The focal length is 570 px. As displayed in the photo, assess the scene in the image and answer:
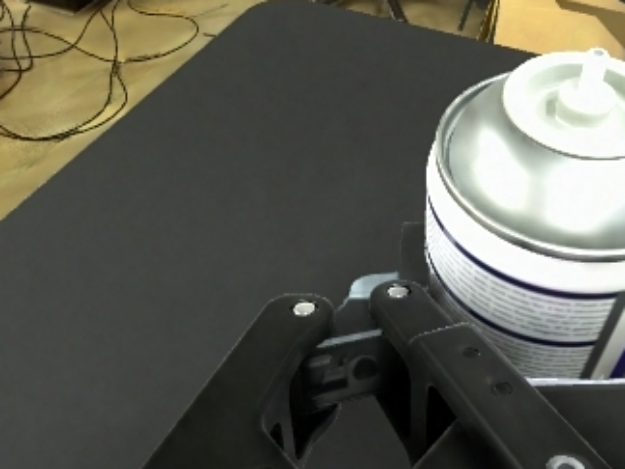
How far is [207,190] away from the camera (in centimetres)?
47.6

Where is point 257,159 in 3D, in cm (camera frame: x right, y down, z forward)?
(-3.8, -6.4, 49.4)

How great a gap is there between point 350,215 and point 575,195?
1.153 feet

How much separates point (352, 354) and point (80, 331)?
0.327 meters

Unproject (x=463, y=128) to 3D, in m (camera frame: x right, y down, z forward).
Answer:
(0.031, -0.021, 0.110)

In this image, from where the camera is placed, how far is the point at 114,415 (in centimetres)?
36.4

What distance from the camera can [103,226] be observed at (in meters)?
0.462

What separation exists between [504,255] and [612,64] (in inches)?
1.78

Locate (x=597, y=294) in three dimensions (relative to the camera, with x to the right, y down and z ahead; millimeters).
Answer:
(52, 11, 96)

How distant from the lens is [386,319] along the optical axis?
0.363ft

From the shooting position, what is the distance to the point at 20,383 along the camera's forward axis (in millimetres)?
387

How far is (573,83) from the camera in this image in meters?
0.099

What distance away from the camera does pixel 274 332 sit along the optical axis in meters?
0.110

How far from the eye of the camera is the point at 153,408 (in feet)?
1.192

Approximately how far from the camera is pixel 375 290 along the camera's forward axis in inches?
4.73

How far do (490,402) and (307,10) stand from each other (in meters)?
0.628

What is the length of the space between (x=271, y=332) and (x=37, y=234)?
39.9 centimetres
